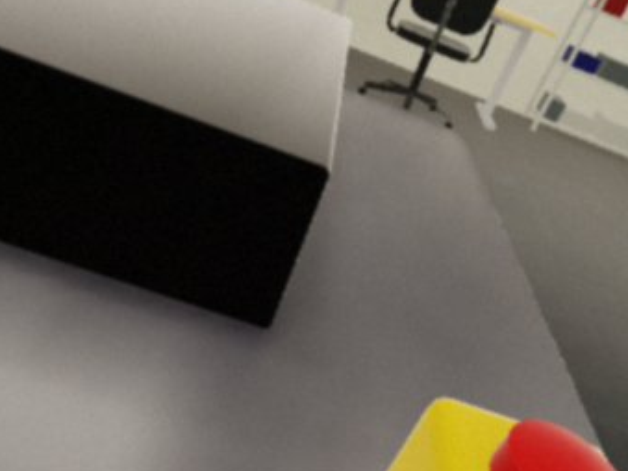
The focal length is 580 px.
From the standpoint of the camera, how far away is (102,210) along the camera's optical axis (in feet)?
0.841

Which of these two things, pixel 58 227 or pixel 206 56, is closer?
pixel 58 227

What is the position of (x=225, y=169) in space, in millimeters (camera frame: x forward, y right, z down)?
(244, -39, -27)

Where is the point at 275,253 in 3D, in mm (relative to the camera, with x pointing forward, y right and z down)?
(260, -20, 8)

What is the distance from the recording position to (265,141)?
244 mm

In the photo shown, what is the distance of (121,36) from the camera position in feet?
0.970

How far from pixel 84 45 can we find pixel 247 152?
0.095m

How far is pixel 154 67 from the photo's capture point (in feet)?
0.897

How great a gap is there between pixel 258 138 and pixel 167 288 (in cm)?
8.5

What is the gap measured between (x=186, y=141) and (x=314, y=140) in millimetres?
59

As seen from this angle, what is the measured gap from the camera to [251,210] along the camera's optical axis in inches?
9.90

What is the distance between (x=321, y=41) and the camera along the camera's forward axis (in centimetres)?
46.1

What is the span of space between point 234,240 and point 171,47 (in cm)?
11.8

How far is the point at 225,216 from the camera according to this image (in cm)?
25.3

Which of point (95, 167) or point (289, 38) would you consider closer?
point (95, 167)

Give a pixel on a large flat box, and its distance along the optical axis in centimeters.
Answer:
[147,95], 24.1 centimeters

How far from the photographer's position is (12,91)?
0.235 metres

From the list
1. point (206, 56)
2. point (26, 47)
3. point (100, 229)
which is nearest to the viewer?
point (26, 47)
